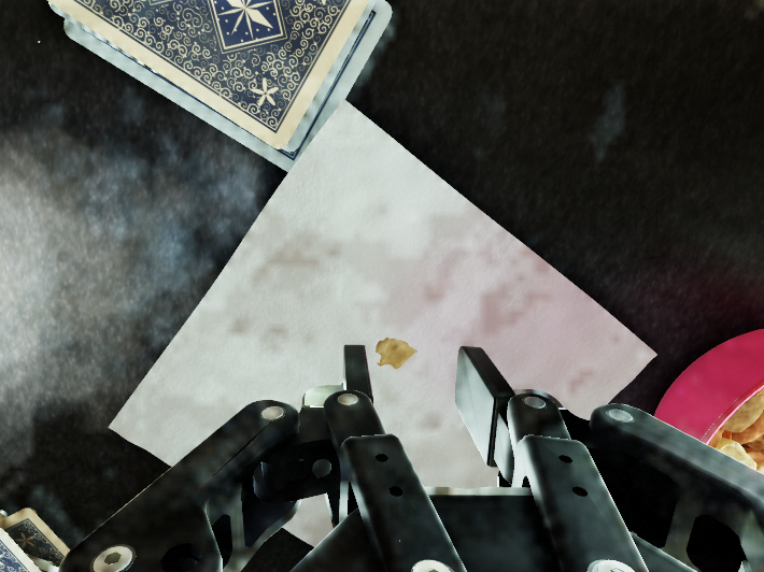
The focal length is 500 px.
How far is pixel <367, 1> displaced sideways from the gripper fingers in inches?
left 0.6 inches
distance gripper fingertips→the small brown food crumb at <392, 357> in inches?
1.3 inches
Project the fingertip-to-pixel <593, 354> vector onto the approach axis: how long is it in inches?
1.3 inches
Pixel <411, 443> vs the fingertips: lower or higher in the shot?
lower
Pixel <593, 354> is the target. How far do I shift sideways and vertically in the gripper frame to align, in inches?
right 3.2 inches and down 0.4 inches
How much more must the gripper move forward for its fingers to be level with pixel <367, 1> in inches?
1.2 inches
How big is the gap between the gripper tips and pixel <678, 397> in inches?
4.5 inches
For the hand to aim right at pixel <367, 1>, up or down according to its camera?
up
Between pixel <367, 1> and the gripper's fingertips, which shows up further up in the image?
pixel <367, 1>
